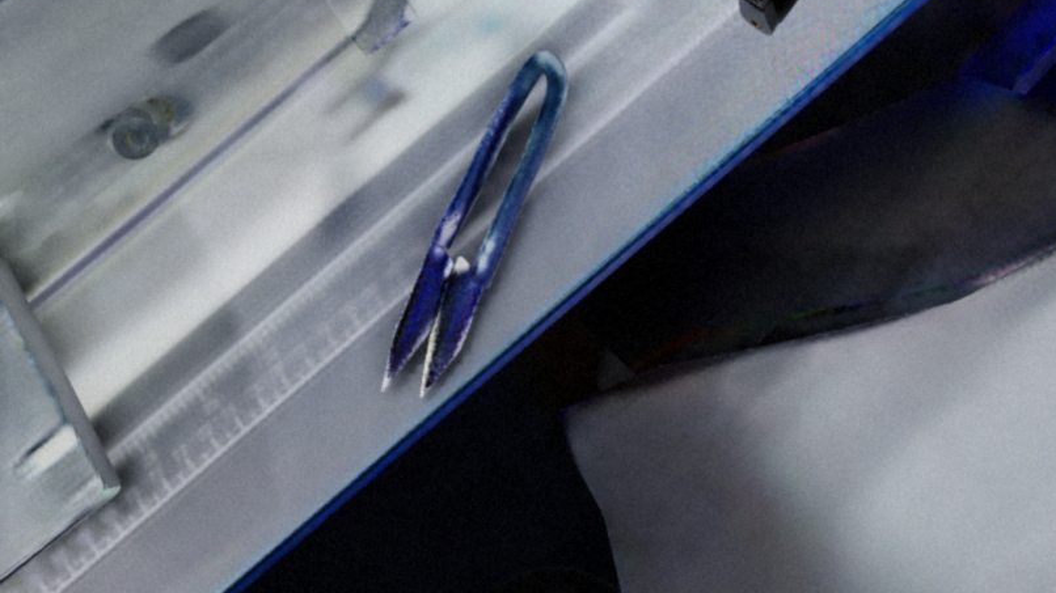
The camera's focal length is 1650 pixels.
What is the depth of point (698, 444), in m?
0.73
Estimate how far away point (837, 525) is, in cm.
70.0
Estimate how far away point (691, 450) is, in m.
0.74
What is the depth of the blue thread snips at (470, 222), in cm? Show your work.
Real size ≈ 2.4 cm
Opposite edges: (444, 211), (508, 239)
Size in the image = √((508 - 444)² + (239 - 211)²) = 70 px
Distance from the camera = focal length × real size / size in the image = 1650 × 2.4 / 70 = 56.6 cm
